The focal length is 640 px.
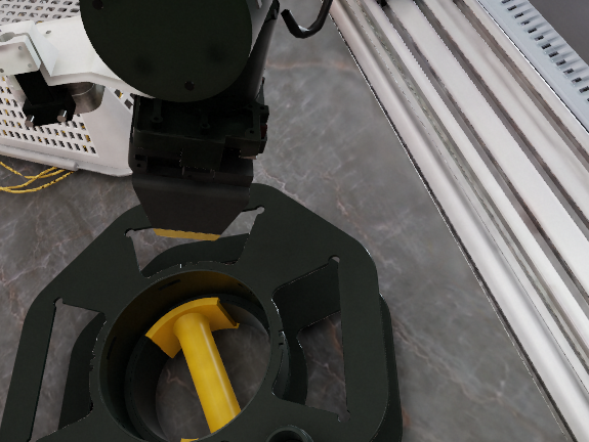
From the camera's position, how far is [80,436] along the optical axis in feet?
1.289

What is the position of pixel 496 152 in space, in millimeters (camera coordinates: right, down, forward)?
(160, -54, 521)

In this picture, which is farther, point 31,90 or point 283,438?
point 283,438

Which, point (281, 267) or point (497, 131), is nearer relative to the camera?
point (281, 267)

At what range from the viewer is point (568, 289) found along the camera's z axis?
44.5cm

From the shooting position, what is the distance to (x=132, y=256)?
18.23 inches

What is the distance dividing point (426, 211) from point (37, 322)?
1.001ft

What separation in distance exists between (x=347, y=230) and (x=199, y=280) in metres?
0.132

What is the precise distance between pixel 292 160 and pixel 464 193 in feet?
0.493

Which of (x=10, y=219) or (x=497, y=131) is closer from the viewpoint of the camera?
(x=497, y=131)

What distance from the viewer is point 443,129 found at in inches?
21.96

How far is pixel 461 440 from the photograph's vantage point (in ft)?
1.334

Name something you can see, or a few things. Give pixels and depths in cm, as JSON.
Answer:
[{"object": "black cable reel", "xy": [296, 286], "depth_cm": 48.8}]

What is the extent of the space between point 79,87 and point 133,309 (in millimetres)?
184

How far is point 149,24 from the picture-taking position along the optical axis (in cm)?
20.5

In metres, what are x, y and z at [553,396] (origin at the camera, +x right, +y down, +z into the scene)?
(0.167, 0.114, 0.419)

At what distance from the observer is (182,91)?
0.220 metres

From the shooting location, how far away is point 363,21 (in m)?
0.678
